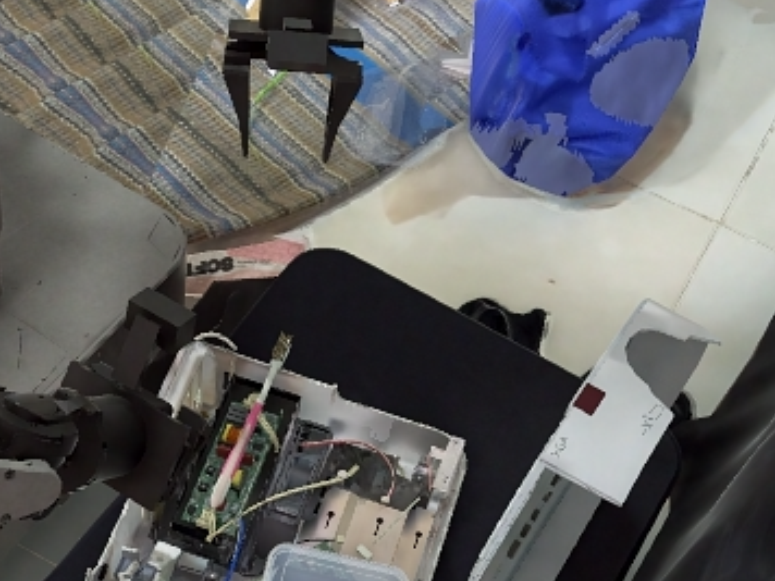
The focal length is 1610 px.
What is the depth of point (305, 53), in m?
1.139
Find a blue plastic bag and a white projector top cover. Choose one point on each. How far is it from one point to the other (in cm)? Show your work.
Blue plastic bag: pixel (584, 94), depth ≈ 189.7 cm
White projector top cover: pixel (597, 451), depth ≈ 113.8 cm
Difference in the image plane ≈ 35.7 cm
Depth difference = 189.7 − 113.8 = 75.9 cm
Straight-line distance = √(difference in the image plane² + depth difference²) = √(35.7² + 75.9²) = 83.9 cm
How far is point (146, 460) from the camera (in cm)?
110.6
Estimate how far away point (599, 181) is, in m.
1.945
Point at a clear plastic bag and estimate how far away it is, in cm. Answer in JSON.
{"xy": [390, 122], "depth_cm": 196.3}
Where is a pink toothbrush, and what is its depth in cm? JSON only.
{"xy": [279, 347], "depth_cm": 138.8}
